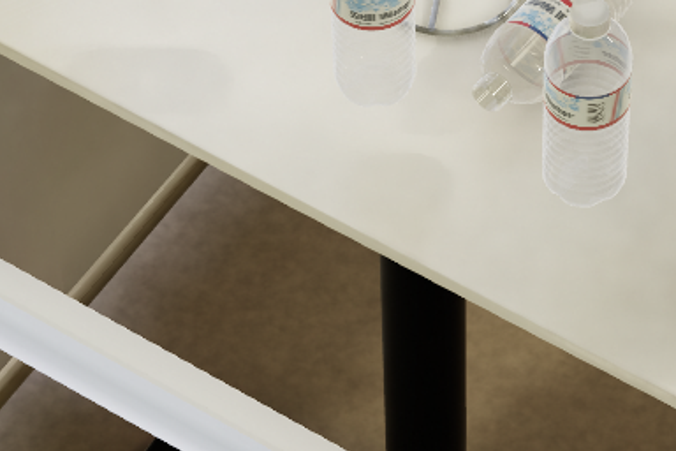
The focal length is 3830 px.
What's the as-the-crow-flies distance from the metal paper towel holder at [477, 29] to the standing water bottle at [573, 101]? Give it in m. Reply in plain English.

The direct distance between the metal paper towel holder at [477, 29] and the standing water bottle at [573, 101] works out to 0.23m.

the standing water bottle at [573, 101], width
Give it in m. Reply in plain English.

The width of the standing water bottle at [573, 101] is 0.06m.

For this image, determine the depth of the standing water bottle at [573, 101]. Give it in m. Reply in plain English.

Measured from the camera, the standing water bottle at [573, 101] is 2.76m away.

